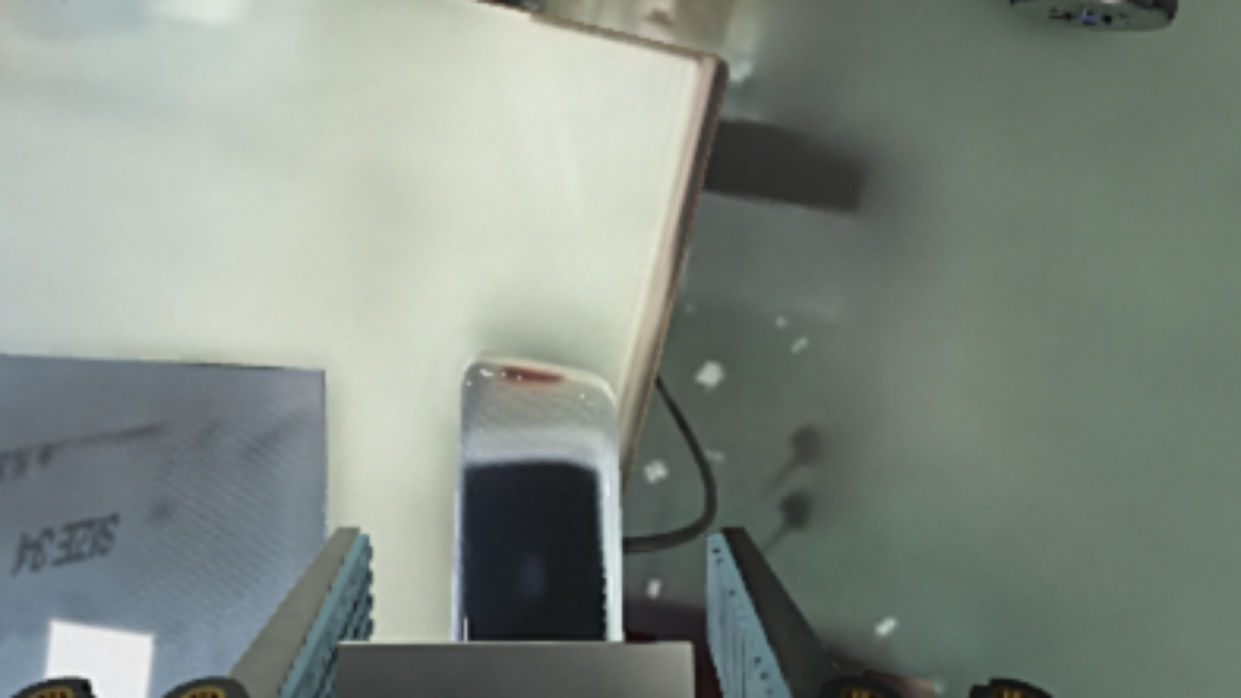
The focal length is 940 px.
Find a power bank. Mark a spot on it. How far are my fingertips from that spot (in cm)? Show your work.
Where the fingertips would meet: pixel (541, 572), depth ≈ 20.0 cm
Power bank: pixel (525, 475), depth ≈ 21.3 cm
Forward = object depth - fingertip depth = 21.3 - 20.0 = 1.3 cm
Right of the fingertips ≈ -0.4 cm
Down from the fingertips ≈ -1.7 cm
Total distance = √(forward² + right² + down²) = √(1.3² + (-0.4)² + (-1.7)²) = 2.2 cm
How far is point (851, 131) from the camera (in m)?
0.980
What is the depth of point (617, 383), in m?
0.231
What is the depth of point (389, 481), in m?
0.233
